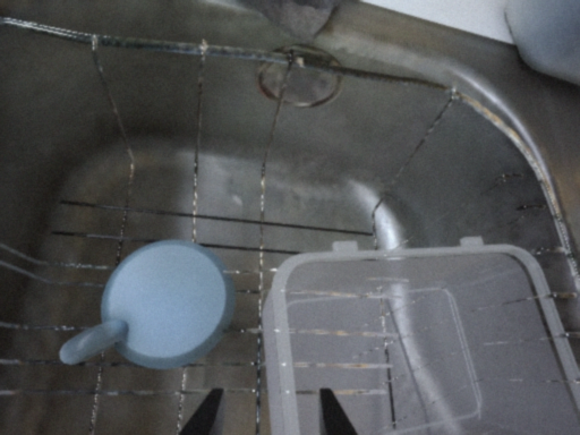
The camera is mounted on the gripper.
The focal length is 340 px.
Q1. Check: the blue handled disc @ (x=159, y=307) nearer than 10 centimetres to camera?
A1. No

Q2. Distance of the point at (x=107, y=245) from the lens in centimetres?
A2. ~31 centimetres

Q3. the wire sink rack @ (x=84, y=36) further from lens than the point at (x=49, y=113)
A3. No

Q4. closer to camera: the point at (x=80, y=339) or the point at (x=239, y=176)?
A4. The point at (x=80, y=339)

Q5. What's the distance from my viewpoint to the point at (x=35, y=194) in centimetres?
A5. ~26 centimetres

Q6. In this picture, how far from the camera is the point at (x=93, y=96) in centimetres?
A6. ~26 centimetres

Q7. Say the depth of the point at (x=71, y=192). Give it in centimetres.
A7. ~31 centimetres

